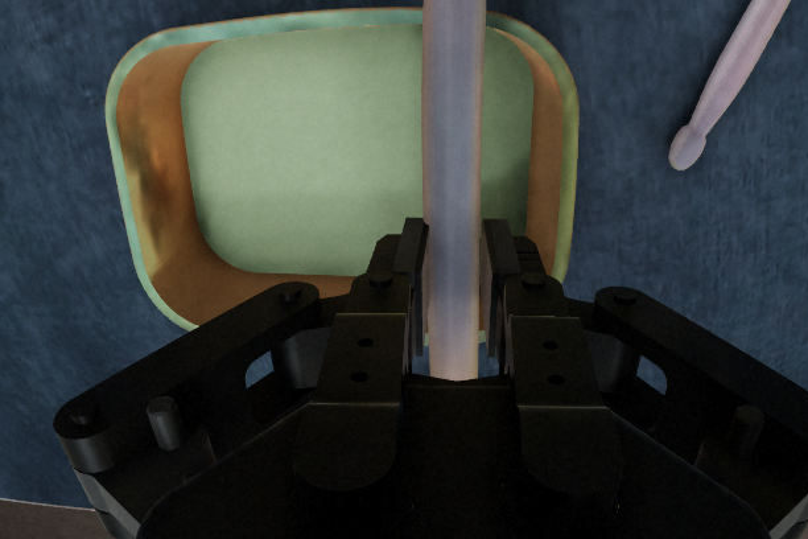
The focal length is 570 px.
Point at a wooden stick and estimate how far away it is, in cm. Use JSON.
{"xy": [446, 182], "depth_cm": 14.1}
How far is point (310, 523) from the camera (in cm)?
6.2
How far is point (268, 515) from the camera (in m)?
0.064
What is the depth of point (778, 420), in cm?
7.6
